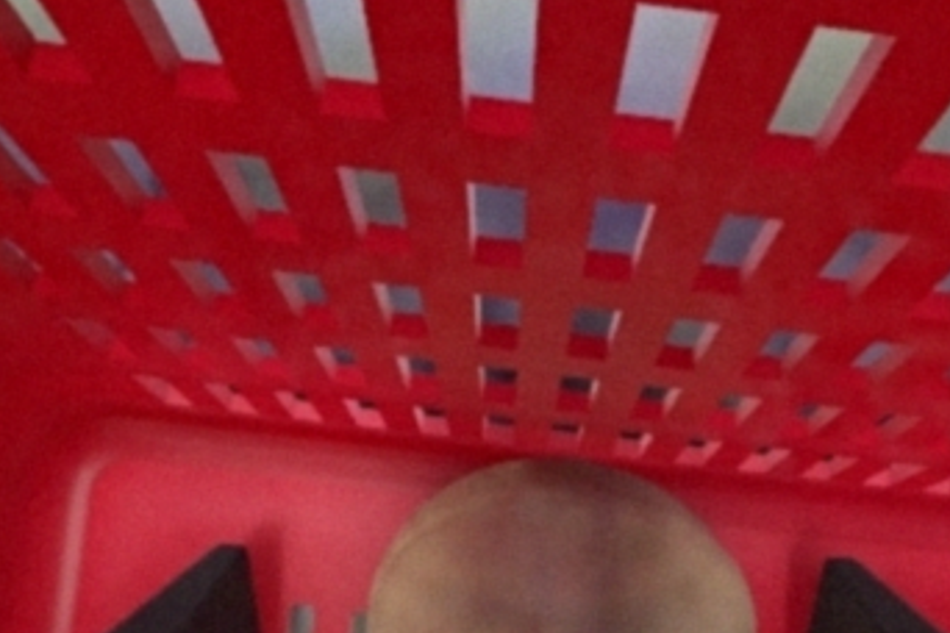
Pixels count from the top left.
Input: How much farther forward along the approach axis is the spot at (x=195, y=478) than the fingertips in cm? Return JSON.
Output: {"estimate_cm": 1.7}
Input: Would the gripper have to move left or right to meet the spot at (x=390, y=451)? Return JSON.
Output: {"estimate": "left"}
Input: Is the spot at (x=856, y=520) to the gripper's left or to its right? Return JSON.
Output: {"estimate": "right"}
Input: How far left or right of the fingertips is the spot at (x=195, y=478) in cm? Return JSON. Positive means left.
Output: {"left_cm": 4.0}
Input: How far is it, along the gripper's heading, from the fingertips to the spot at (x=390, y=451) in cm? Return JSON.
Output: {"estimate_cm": 1.9}
